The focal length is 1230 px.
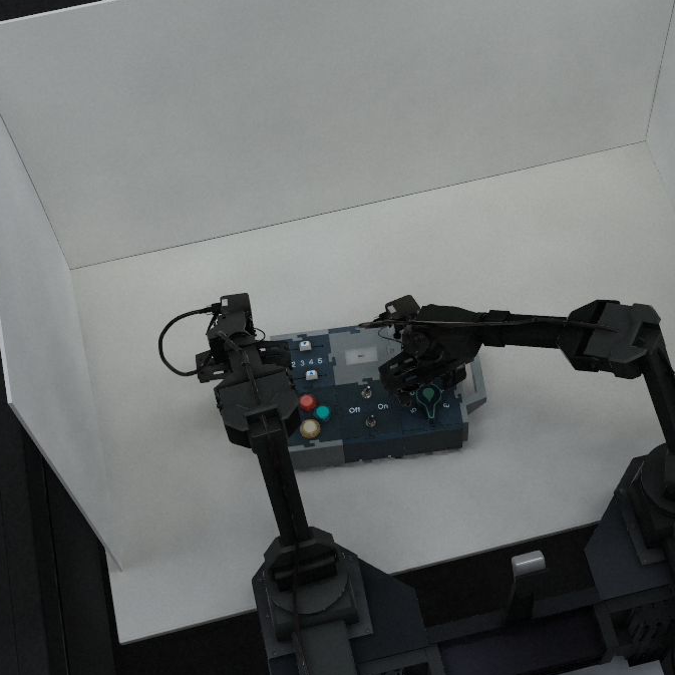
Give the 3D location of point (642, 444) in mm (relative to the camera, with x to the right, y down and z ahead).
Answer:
(519, 182, 2064)

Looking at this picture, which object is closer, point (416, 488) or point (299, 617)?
point (299, 617)

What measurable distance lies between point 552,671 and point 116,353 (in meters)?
0.94

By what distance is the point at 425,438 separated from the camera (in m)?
2.02

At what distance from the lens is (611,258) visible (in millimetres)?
2253

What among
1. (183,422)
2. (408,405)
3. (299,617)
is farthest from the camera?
(183,422)

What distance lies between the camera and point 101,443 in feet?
6.99

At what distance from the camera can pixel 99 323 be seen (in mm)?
2250

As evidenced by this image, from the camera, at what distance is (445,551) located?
199.3 cm

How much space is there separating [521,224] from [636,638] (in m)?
0.82

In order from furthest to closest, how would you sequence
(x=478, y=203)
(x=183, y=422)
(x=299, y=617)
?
(x=478, y=203)
(x=183, y=422)
(x=299, y=617)

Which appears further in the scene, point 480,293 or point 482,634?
point 480,293

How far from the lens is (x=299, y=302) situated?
7.369 ft

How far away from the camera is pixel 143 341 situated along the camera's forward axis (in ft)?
7.30

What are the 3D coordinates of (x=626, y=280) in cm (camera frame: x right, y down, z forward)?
(52.6, -10.5, 222.7)

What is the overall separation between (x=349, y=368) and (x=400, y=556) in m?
0.33

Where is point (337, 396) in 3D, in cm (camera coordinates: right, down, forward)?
(0.0, 9.8, 205.0)

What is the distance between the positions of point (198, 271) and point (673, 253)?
0.88 metres

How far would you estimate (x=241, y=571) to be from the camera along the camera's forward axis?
2.00 metres

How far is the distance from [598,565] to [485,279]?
24.20 inches

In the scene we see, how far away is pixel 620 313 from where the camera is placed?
1618 mm

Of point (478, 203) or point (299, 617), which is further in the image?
point (478, 203)

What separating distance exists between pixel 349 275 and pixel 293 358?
0.25 metres
